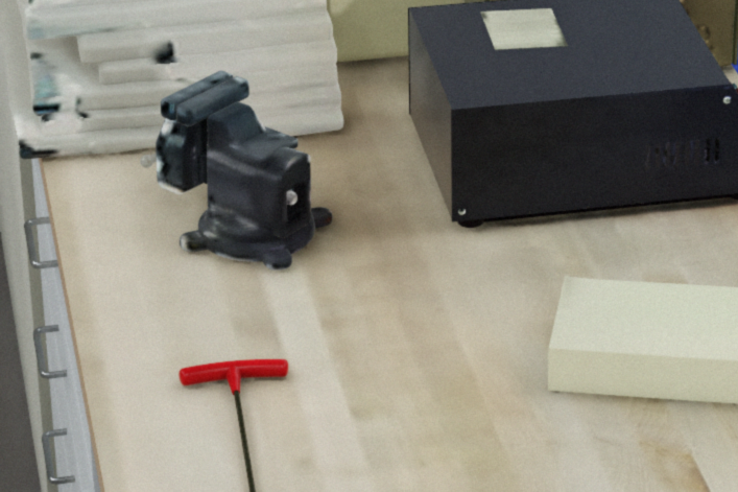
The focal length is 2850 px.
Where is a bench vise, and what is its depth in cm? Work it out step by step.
Pixel: (278, 198)
Endpoints: (189, 85), (278, 270)
Apparent span = sqrt((278 - 189)**2 + (270 - 85)**2) = 205 px
Actual span ~ 21.5 cm
Depth = focal length * actual span / apparent span = 2850 * 21.5 / 205 = 298.9 cm
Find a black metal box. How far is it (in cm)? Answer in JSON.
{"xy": [650, 119], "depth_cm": 300.6}
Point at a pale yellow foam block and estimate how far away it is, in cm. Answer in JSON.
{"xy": [623, 319], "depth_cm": 277.2}
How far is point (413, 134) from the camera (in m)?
3.207
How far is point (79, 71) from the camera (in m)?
3.182
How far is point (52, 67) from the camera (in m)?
3.187
